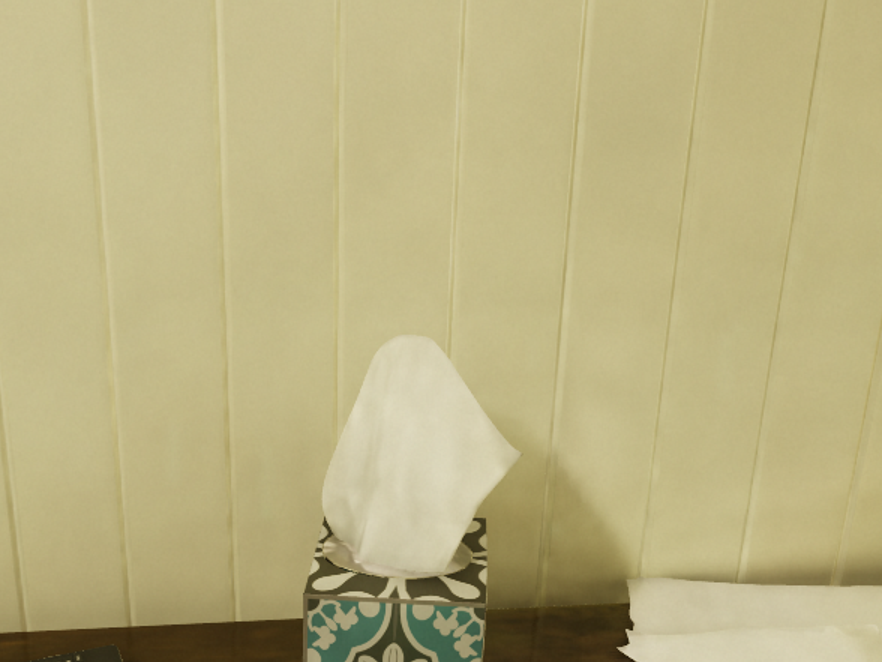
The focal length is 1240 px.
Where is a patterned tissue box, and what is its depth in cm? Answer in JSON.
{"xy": [375, 598], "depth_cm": 76.4}
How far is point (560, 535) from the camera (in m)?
1.00
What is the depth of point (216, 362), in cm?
91.4
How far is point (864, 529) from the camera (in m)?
1.02
